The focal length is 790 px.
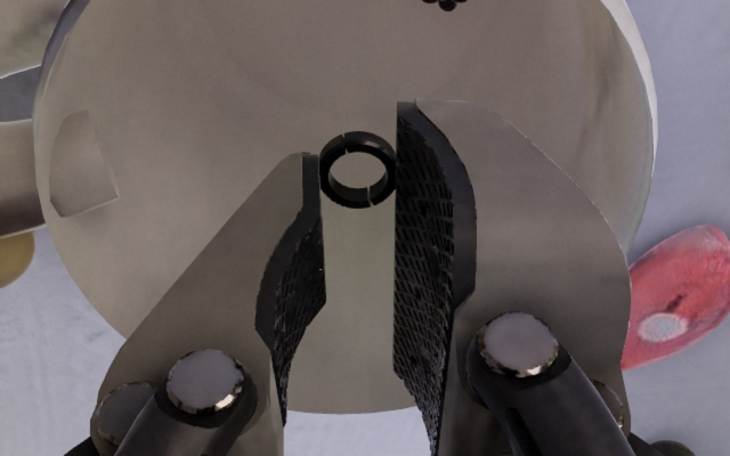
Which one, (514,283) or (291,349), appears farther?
(291,349)

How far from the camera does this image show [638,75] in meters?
0.115

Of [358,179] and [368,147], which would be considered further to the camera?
[358,179]

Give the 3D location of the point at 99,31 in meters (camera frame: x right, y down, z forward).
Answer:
(-0.048, -0.036, 0.142)

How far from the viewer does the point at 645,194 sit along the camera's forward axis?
0.126 meters

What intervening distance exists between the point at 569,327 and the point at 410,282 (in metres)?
0.031

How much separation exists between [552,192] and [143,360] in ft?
0.172

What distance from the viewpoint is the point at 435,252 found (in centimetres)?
10.3

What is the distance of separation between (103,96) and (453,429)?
9.7cm

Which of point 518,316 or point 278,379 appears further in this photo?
point 278,379

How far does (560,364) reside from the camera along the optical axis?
7.9 cm

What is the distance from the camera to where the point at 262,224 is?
0.355 feet

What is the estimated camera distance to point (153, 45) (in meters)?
0.179

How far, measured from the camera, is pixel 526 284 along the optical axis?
86 millimetres

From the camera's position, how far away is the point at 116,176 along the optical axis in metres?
0.154

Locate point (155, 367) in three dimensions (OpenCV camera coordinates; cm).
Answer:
(-2.5, 1.7, 9.5)

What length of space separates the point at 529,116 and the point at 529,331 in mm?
110
